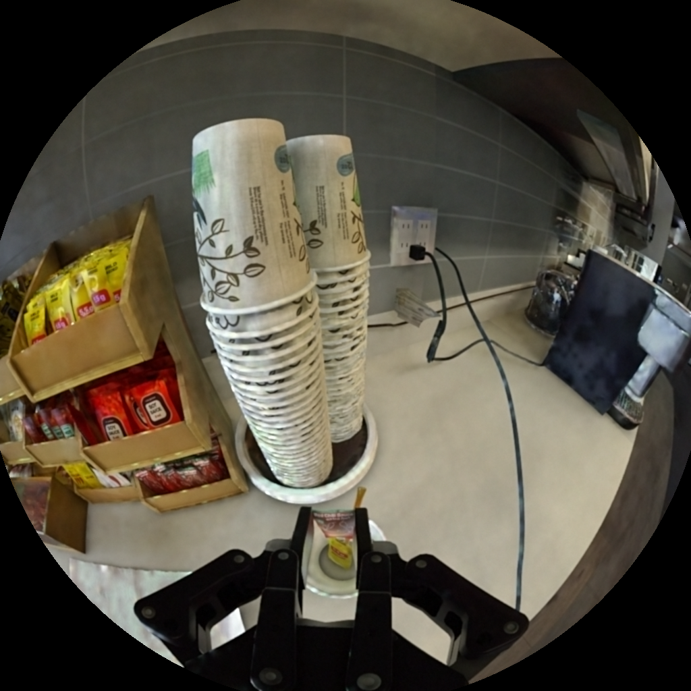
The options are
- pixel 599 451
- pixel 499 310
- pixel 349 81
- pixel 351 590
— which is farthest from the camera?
pixel 499 310

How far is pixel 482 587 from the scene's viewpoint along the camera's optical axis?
0.176 m

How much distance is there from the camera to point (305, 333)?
0.176 m

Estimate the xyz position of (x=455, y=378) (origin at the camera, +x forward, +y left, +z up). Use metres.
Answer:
(0.500, -0.239, -0.071)

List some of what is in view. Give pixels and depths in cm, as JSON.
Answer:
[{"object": "chili sachet", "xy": [335, 519], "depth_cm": 12.0}, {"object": "yellow packets", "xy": [98, 283], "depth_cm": 12.7}, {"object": "coffee machine", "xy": [619, 322], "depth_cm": 29.4}]

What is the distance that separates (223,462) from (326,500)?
155mm

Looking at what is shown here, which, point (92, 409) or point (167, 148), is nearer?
point (92, 409)

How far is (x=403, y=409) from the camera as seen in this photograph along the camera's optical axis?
0.439 meters

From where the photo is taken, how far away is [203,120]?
19.7 centimetres

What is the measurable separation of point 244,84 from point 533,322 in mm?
948

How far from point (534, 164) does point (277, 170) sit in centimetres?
81.0

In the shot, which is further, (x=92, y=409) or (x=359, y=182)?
(x=359, y=182)

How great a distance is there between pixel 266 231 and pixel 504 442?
471 millimetres

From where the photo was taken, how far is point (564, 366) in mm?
455

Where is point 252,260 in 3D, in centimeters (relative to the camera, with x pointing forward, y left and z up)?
(12.7, 5.2, 4.8)

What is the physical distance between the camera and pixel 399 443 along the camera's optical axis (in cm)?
38.2

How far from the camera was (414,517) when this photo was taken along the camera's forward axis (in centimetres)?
27.9

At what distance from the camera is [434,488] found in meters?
0.313
